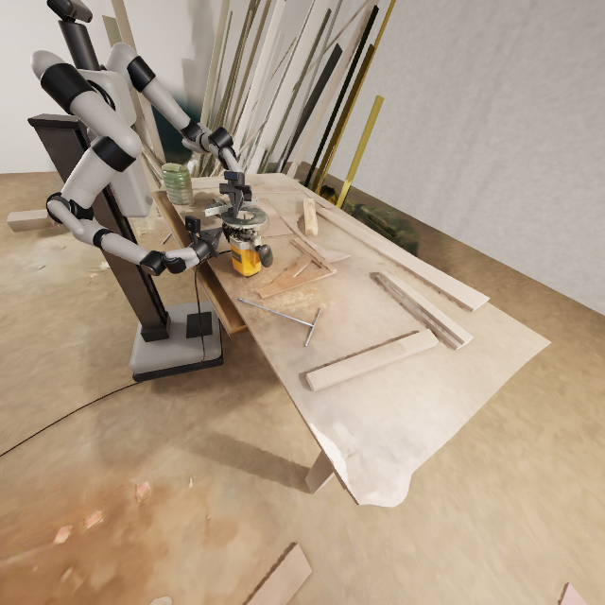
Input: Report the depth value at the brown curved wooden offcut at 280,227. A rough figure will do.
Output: Around 53 inches.
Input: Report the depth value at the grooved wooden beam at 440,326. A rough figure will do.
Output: Around 34 inches.
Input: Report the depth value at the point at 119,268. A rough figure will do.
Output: Around 42 inches.
